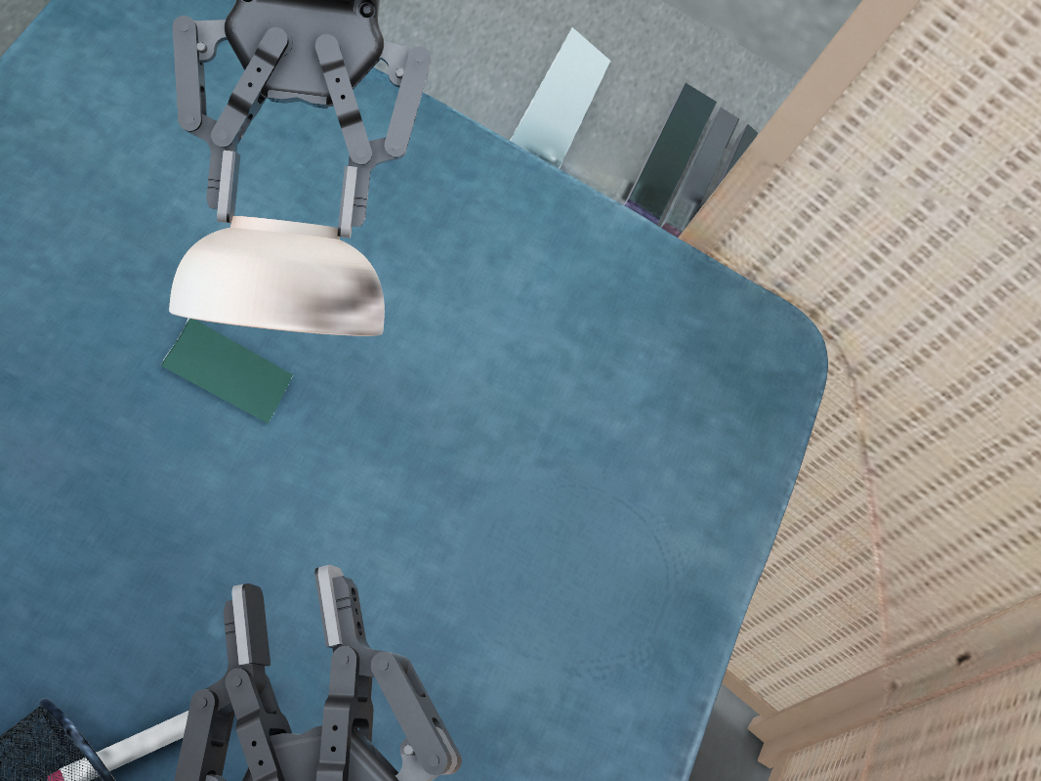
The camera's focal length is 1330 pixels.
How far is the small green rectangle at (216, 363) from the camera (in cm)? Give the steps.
Actual span: about 8.6 cm
Edges: (175, 341), (281, 398)
Span in the image = sqrt((281 - 175)^2 + (398 - 341)^2) = 120 px
Distance = focal length * actual span / span in the image = 1330 * 8.6 / 120 = 95.3 cm
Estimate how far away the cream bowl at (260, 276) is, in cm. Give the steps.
Actual span: about 10.7 cm
Edges: (179, 264), (381, 286)
Span in the image = sqrt((381 - 179)^2 + (286 - 264)^2) = 203 px
Distance = focal length * actual span / span in the image = 1330 * 10.7 / 203 = 70.1 cm
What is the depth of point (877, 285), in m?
1.086
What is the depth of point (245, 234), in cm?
69.3
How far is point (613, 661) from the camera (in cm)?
94.8
